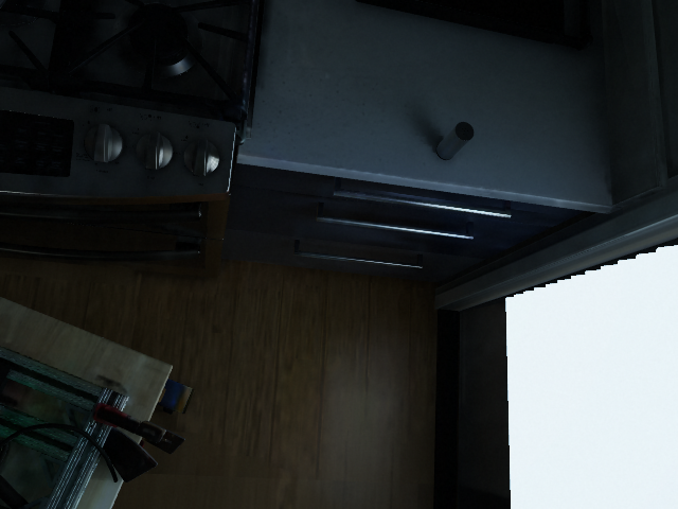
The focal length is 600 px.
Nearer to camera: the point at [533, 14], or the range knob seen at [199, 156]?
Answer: the range knob seen at [199, 156]
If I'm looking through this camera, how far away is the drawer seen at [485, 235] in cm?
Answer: 135.3 centimetres
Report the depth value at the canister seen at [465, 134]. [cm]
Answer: 93.8 centimetres
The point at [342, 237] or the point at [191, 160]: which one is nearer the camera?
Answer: the point at [191, 160]
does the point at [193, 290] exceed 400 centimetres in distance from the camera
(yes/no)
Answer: no
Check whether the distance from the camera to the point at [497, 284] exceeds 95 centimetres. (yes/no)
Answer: yes
